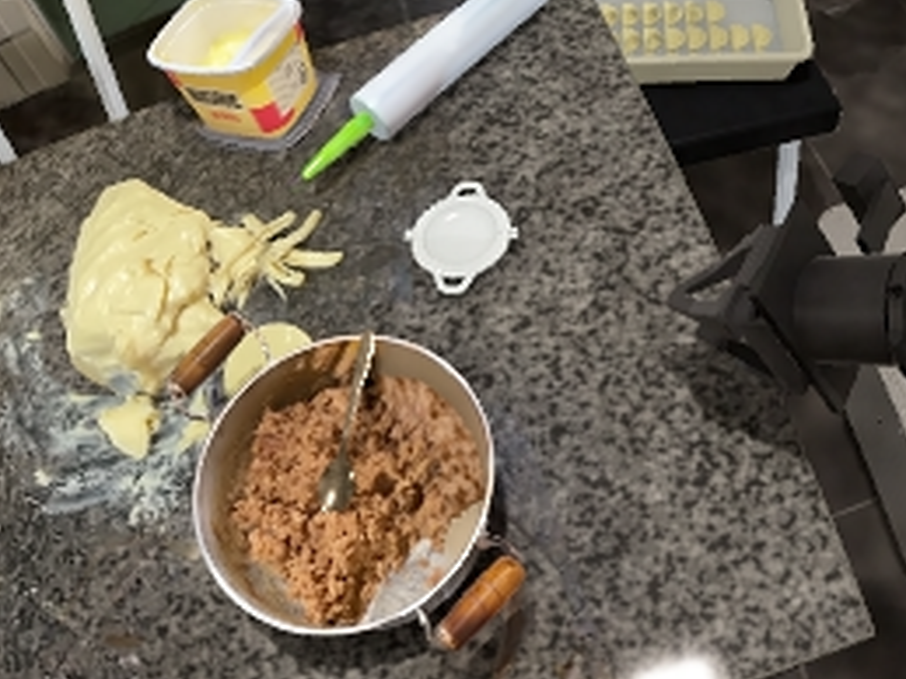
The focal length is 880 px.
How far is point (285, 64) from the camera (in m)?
0.731
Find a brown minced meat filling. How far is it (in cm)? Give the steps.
Pixel: (351, 551)
Edges: (248, 584), (443, 399)
Size in the image = sqrt((443 - 248)^2 + (584 - 399)^2) = 269 px
Actual size ≈ 16.9 cm
Depth = focal length * actual size / size in the image = 880 * 16.9 / 269 = 55.3 cm
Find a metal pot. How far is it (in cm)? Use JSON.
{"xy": [257, 393], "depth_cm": 54.9}
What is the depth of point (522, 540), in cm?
54.3
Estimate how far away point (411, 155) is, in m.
0.735
